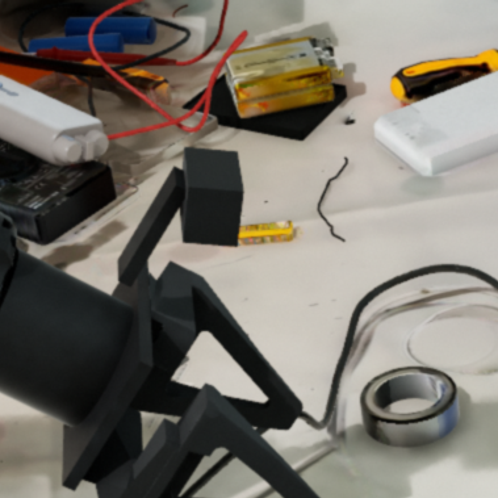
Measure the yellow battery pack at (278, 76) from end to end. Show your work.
True size ≈ 7.4 cm
Opposite edges: (228, 86), (341, 64)
Apparent size = sqrt((341 - 228)^2 + (86 - 64)^2) = 115 px
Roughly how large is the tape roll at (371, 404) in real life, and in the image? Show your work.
True size ≈ 5.0 cm
Opposite edges: (361, 412), (458, 401)
Apparent size = sqrt((458 - 361)^2 + (412 - 401)^2) = 98 px
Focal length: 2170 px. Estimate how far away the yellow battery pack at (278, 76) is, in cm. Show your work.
Distance = focal length * true size / apparent size = 2170 * 7.4 / 115 = 139.6 cm
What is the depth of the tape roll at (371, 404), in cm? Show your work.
Distance = focal length * true size / apparent size = 2170 * 5.0 / 98 = 110.7 cm
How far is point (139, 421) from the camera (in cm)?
92.2
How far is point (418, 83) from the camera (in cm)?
138.0
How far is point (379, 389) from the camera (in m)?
1.13
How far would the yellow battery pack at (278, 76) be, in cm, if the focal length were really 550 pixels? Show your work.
Distance = focal length * true size / apparent size = 550 * 7.4 / 115 = 35.4 cm
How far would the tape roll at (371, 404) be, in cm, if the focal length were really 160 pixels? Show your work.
Distance = focal length * true size / apparent size = 160 * 5.0 / 98 = 8.2 cm
